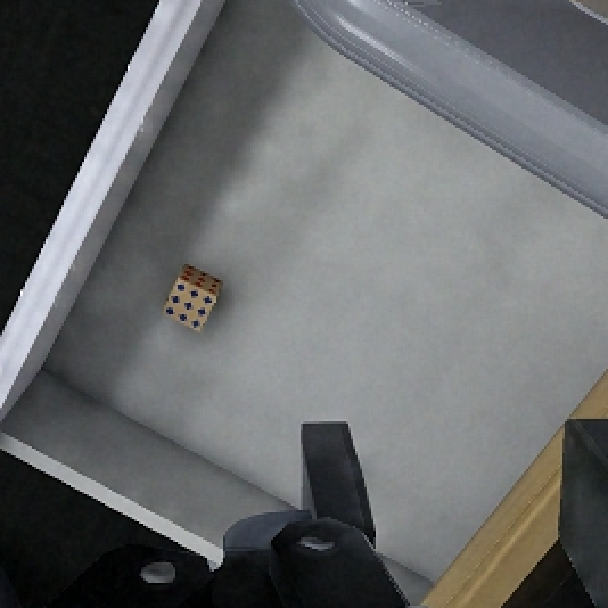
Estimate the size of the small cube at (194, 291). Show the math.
Physical size: about 3.7 cm
Edges: (180, 322), (204, 273)
Size in the image = sqrt((204 - 180)^2 + (322 - 273)^2) = 55 px
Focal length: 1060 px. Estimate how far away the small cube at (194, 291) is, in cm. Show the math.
Distance from the camera = focal length * physical size / size in the image = 1060 * 3.7 / 55 = 71.3 cm
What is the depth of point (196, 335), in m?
0.732
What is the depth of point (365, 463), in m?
0.756
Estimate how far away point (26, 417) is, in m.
0.704
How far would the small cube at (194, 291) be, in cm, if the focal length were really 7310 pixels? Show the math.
Distance from the camera = focal length * physical size / size in the image = 7310 * 3.7 / 55 = 491.8 cm
